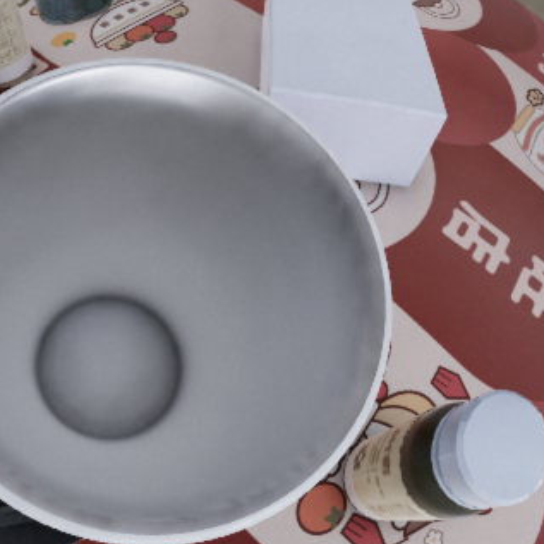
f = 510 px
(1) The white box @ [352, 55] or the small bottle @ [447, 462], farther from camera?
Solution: The white box
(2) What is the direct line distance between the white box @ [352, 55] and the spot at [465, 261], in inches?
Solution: 5.0 inches
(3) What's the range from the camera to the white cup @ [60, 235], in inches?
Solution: 5.4 inches
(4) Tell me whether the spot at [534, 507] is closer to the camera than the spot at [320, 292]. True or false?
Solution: False
